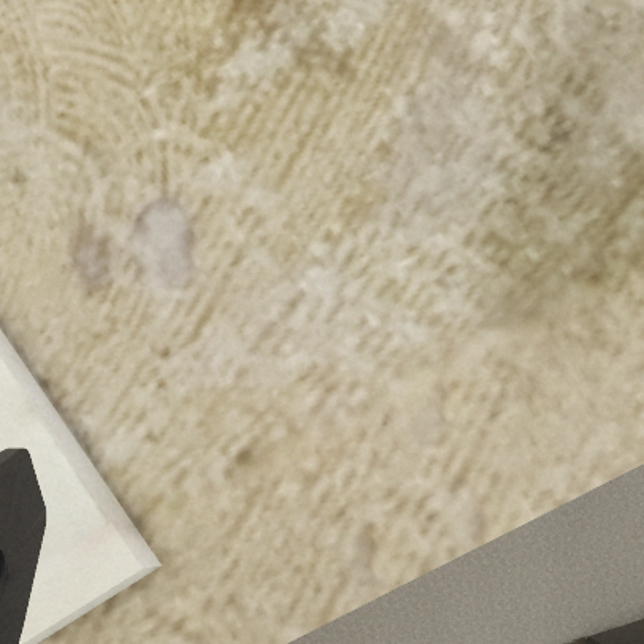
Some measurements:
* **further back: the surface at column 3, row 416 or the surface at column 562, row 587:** The surface at column 562, row 587.
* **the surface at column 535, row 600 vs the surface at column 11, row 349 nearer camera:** The surface at column 11, row 349.
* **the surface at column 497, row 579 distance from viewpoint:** 38.2 inches.
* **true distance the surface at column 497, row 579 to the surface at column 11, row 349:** 32.6 inches.
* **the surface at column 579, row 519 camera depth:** 38.5 inches.
